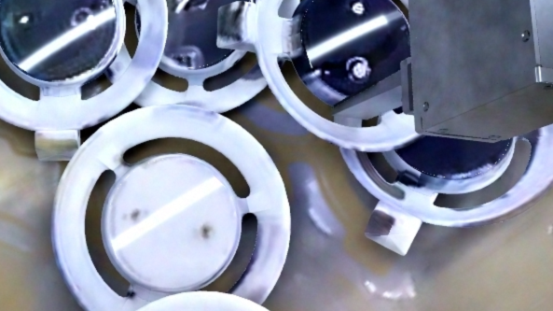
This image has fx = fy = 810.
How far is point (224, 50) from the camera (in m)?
0.503
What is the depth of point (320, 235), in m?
0.489
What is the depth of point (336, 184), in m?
0.501
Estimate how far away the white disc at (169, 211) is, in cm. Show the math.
Real size ~ 13.6 cm
Opposite edges: (51, 232), (285, 191)
Size in the image = sqrt((285 - 51)**2 + (232 - 191)**2) = 238 px
Depth = focal length * real size / size in the image = 810 * 13.6 / 238 = 46.3 cm
